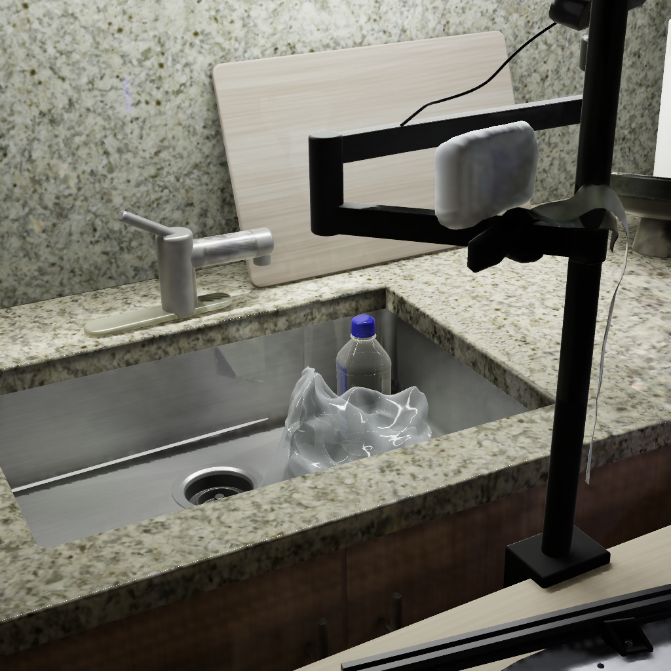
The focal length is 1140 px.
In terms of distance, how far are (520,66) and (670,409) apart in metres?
0.707

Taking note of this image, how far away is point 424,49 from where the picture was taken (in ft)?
5.330

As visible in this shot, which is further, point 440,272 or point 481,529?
point 440,272

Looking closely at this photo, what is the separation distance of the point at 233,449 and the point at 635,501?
0.519 metres

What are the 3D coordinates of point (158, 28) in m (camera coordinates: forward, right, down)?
(1.452, -0.224, -0.389)

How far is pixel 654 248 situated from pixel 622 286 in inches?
4.93

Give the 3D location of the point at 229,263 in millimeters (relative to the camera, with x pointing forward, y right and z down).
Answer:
(1624, -150, -102)

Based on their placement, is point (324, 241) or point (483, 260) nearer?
point (483, 260)

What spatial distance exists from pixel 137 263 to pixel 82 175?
148 mm

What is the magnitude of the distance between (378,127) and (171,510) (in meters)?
0.577

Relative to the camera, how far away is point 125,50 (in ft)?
4.734

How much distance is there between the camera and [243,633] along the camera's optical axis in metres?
1.071

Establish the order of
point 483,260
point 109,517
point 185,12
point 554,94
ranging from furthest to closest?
point 554,94 → point 185,12 → point 109,517 → point 483,260

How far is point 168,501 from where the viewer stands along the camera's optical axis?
138.6 centimetres

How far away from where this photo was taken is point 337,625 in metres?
1.122

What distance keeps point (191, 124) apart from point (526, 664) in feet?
2.875

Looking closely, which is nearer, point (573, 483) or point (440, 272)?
point (573, 483)

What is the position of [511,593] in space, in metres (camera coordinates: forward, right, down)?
(1.035, 0.159, 0.233)

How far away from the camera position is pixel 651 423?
3.902 ft

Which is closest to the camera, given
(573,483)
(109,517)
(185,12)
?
(573,483)

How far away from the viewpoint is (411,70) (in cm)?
161.7

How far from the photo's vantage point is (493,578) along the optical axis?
3.938 ft

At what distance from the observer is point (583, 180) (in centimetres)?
91.7
